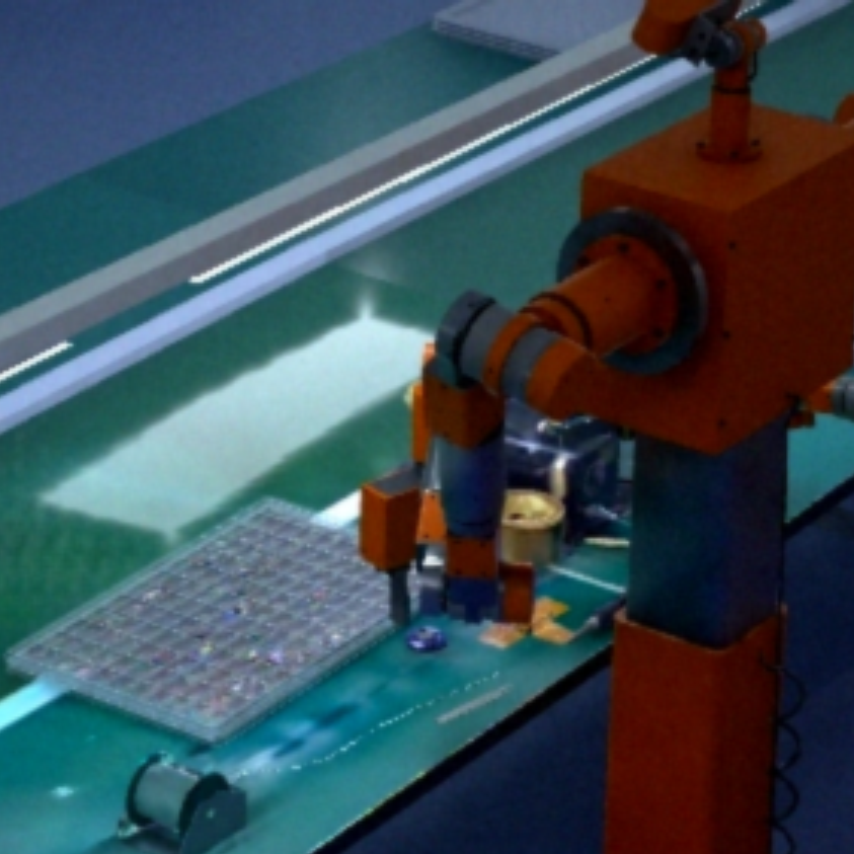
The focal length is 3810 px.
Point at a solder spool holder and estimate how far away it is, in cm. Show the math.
Position in the image: (165, 828)
Endpoints: (128, 792), (233, 833)
Apparent size = √((233 − 128)² + (833 − 792)²) = 113 px
Real size ≈ 11.5 cm
Depth = focal length × real size / apparent size = 3810 × 11.5 / 113 = 387.7 cm
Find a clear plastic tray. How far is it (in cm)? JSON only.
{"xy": [144, 685], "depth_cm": 406.8}
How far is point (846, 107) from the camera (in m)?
4.088
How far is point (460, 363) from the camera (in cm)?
353.8
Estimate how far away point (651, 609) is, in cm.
395.7
